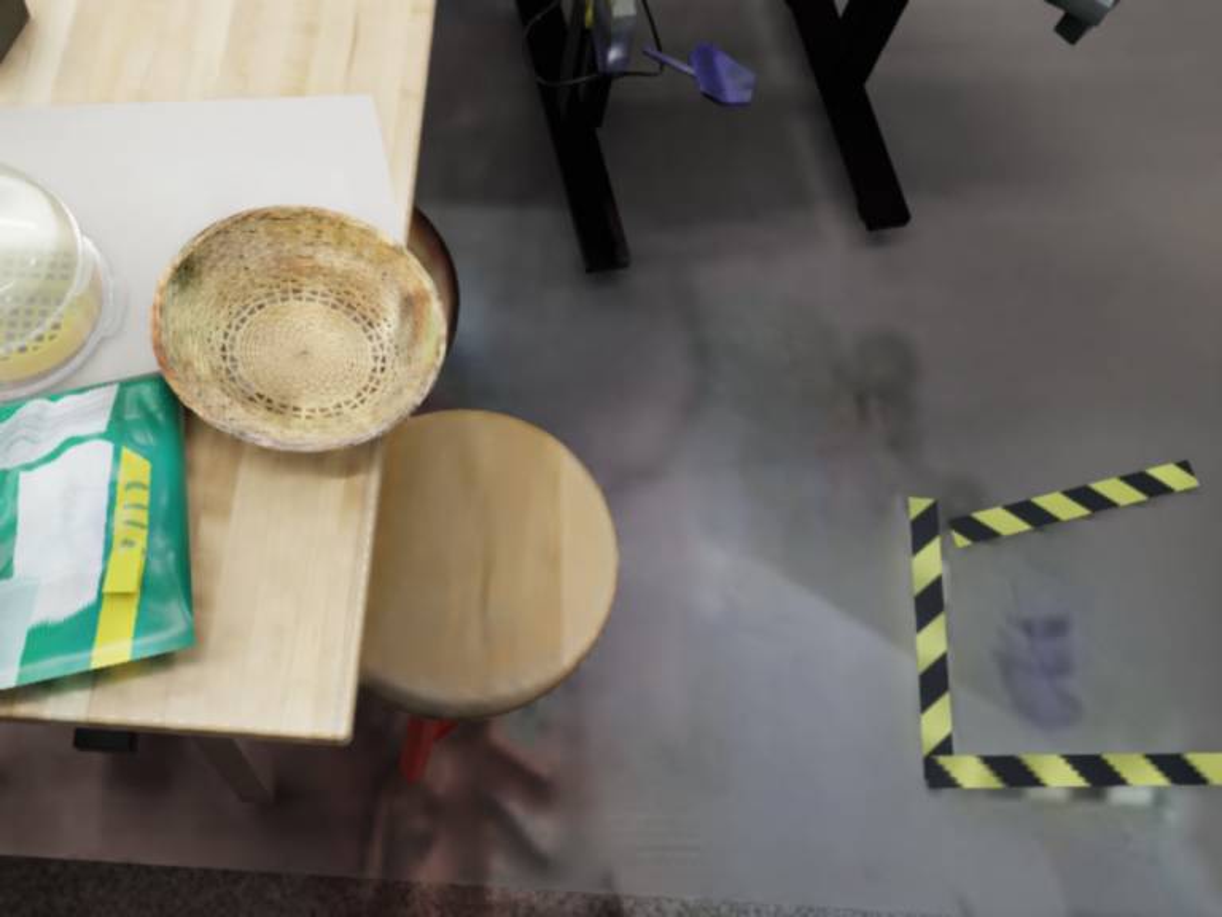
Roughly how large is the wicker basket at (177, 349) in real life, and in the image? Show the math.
Physical span ≈ 22.6 cm
Edges: (154, 292), (442, 364)
Span in pixels = √((442 - 154)² + (364 - 292)²) = 297 px
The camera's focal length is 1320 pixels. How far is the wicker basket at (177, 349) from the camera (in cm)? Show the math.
Distance from the camera = focal length × physical span / span in pixels = 1320 × 22.6 / 297 = 100.4 cm
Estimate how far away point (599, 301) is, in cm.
221.3
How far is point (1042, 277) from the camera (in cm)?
237.3
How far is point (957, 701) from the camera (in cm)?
205.7
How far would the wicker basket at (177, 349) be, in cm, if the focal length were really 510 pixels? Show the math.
Distance from the camera = focal length × physical span / span in pixels = 510 × 22.6 / 297 = 38.8 cm
